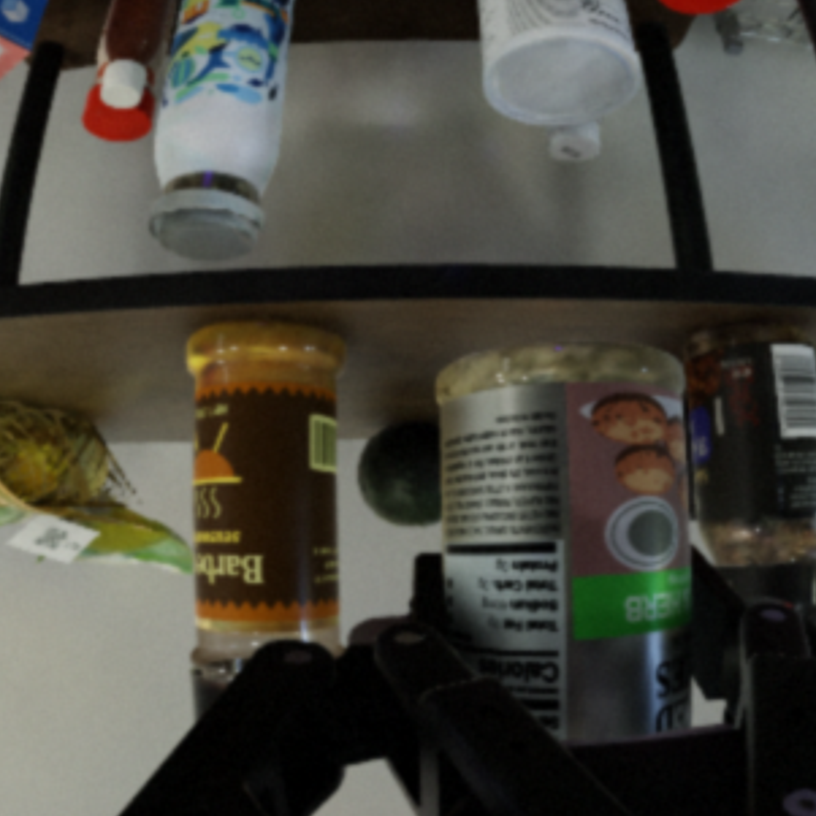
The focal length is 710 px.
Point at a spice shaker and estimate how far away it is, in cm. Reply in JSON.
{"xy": [261, 597], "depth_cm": 20.6}
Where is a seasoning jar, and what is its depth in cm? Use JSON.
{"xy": [763, 370], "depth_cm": 22.6}
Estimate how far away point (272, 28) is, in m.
0.383
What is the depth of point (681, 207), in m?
0.499
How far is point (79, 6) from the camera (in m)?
0.455
